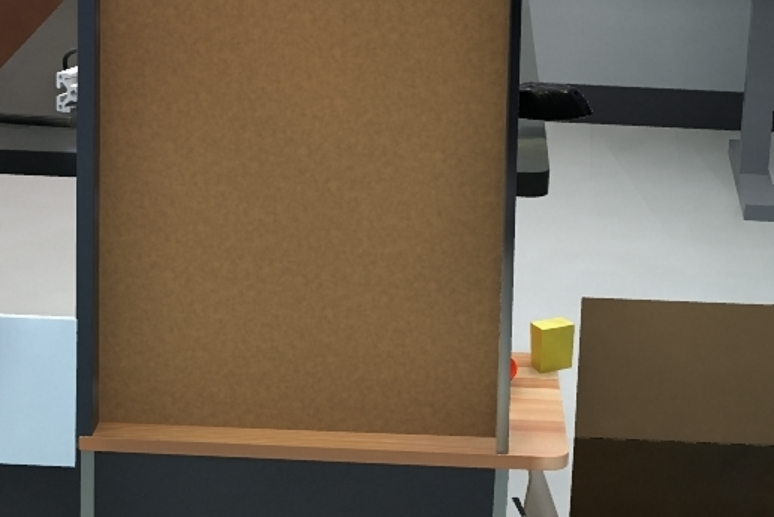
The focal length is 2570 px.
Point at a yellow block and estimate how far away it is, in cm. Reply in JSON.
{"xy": [557, 334], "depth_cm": 227.9}
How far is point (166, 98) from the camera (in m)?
2.03
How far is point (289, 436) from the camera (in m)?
2.10
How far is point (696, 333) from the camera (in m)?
2.83
